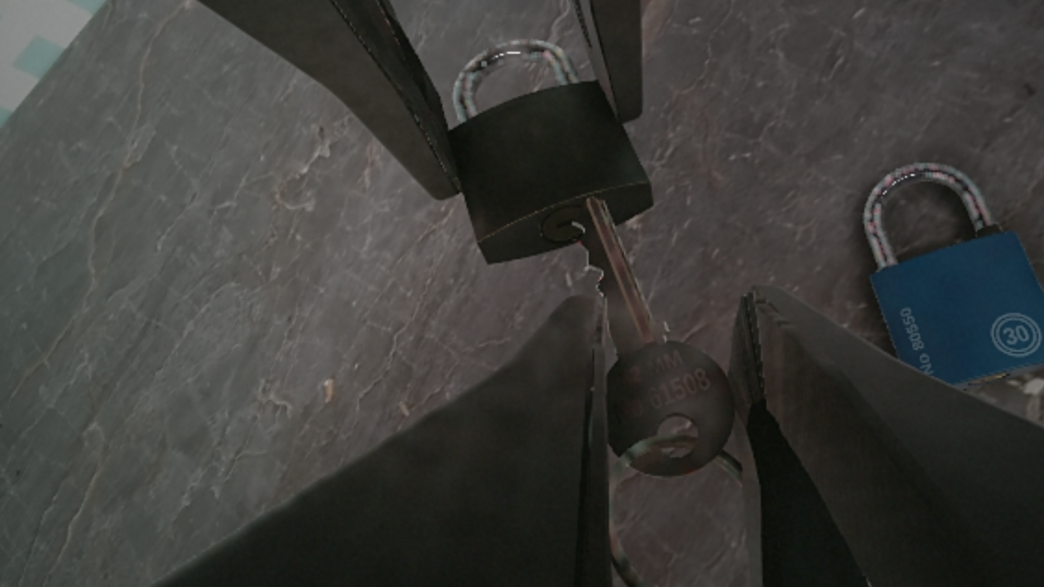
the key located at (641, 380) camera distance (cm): 9.3
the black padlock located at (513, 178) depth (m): 0.131
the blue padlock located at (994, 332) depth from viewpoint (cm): 18.2
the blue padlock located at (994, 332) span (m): 0.062
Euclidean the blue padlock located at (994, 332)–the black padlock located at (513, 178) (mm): 128
